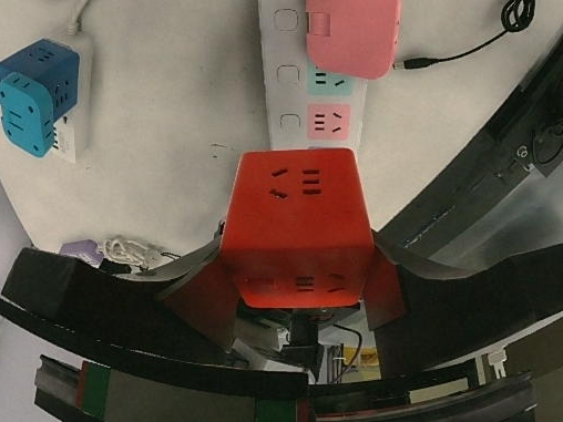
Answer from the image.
**Question:** sideways move needed to align with the pink plug at (368,28), in m?
**Answer:** Right 0.040 m.

**Question:** Tell me the distance from the camera to the light blue flat plug at (22,125). (in m)
**Answer:** 0.139 m.

**Question:** How far do I shift left or right to line up with the light blue flat plug at (22,125), in m?
**Answer:** Left 0.214 m.

